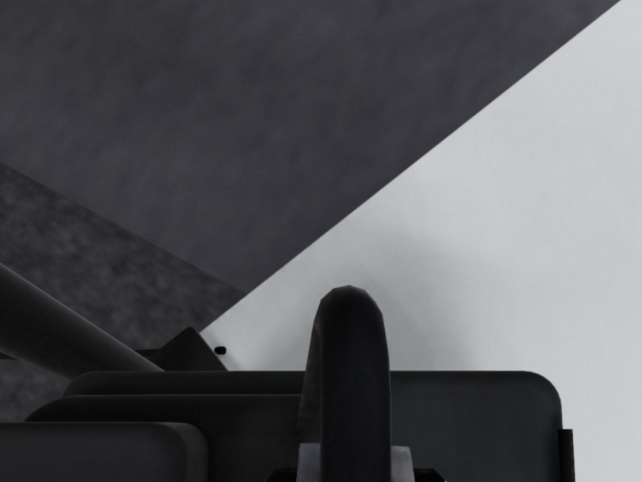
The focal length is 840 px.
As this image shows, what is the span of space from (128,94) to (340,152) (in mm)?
402

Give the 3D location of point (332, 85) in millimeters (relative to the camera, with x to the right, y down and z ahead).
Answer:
(20, -275, 1487)

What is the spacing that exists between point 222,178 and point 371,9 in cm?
41.6

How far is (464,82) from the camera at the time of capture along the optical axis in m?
1.47

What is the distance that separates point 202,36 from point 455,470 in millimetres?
1360

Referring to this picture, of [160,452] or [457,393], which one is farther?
[457,393]

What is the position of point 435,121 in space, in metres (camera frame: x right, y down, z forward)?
(0.198, -0.207, 1.449)

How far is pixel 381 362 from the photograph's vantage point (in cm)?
16.2

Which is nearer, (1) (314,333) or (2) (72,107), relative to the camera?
(1) (314,333)

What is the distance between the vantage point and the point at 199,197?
144.2 cm

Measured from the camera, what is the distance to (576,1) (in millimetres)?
1498

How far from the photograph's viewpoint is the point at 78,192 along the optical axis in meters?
1.46

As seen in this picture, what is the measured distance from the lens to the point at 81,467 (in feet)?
0.70

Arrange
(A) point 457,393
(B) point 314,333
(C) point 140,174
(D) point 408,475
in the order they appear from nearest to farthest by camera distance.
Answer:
1. (D) point 408,475
2. (B) point 314,333
3. (A) point 457,393
4. (C) point 140,174

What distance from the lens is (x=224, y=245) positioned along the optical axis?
1.41 m

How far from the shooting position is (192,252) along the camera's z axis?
4.631 ft

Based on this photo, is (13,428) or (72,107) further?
(72,107)

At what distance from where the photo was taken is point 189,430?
248 millimetres

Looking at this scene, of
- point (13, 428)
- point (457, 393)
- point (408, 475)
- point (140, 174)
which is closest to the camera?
point (408, 475)

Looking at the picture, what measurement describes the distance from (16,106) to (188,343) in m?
1.11

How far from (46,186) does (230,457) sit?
1.31m

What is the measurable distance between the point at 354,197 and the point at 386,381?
1260 millimetres

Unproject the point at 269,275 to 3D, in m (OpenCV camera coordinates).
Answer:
(-0.085, 0.057, 1.388)
